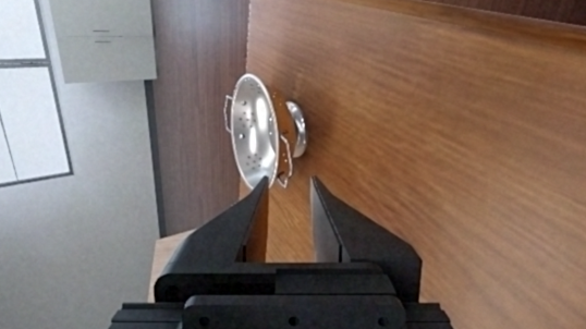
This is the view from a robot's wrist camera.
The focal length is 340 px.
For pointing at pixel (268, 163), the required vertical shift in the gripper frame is down.
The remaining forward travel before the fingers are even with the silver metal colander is 3 inches.
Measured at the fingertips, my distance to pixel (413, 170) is 3 inches.
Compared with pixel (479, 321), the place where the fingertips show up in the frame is higher.
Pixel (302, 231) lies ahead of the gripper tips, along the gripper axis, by 5 inches.
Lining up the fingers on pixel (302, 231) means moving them 1 inch to the right and 3 inches down.
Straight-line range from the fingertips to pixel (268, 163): 5 inches.
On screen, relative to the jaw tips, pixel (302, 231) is lower.
